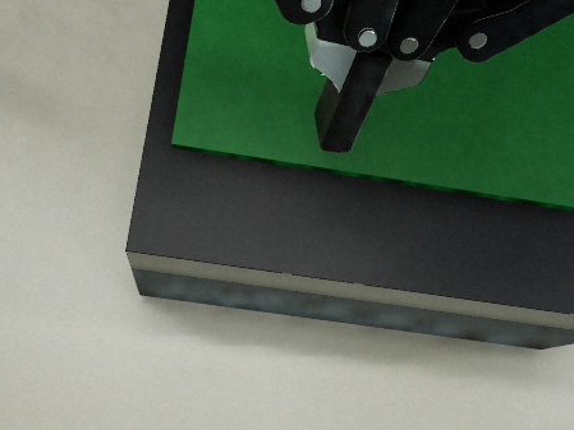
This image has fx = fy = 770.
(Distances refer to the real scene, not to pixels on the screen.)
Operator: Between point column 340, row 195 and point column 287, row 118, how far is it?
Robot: about 36 millimetres
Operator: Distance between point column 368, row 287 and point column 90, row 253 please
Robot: about 158 millimetres
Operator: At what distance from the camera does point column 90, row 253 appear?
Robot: about 382 millimetres
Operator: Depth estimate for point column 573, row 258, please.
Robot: about 301 millimetres
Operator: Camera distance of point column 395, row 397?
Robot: about 384 millimetres
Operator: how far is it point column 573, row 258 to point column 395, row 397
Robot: about 126 millimetres
